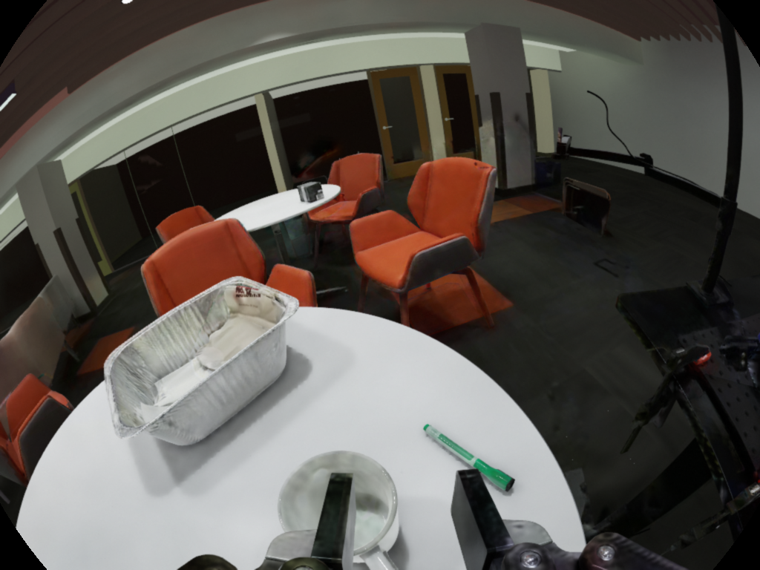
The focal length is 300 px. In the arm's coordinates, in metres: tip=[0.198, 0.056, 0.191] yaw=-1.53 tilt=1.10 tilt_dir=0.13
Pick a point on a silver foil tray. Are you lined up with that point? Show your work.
Silver foil tray: at (235, 384)
Where the gripper would land if it went straight down: (427, 560)
Offset right in the picture ≈ -0.231 m
Offset up in the picture ≈ 0.204 m
Picture right, in the arm's axes = (cos(yaw), sin(yaw)) = (cos(-1.53), sin(-1.53)) = (0.041, -0.999)
Picture up, in the arm's axes = (-sin(yaw), cos(yaw)) = (0.999, 0.041)
Move = offset right · picture right + offset up · picture up = -0.231 · (0.041, -0.999) + 0.204 · (0.999, 0.041) = (0.194, 0.239) m
New position = tip + move = (0.198, 0.056) + (0.194, 0.239) = (0.392, 0.295) m
Distance to move = √(0.194² + 0.239²) = 0.308 m
Lined up (within 0.02 m)? 0.308 ≥ 0.02, so no
